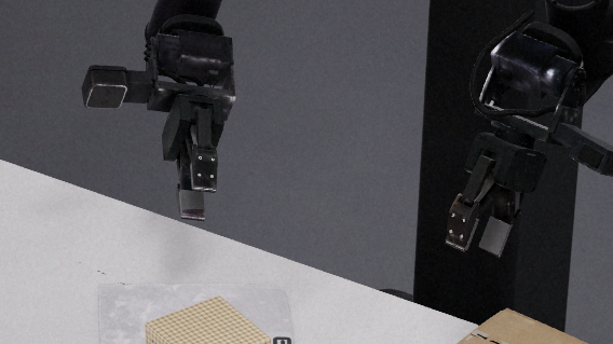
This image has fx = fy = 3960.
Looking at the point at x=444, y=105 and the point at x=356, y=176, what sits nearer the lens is the point at x=444, y=105.
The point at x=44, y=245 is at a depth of 4.65 m.
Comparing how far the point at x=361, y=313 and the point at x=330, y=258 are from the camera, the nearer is the point at x=361, y=313.
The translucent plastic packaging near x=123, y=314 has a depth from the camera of 4.53 m.
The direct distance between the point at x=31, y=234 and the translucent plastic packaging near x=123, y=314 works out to 0.20 m.
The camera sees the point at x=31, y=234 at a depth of 4.67 m.
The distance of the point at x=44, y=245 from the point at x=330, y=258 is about 1.47 m.
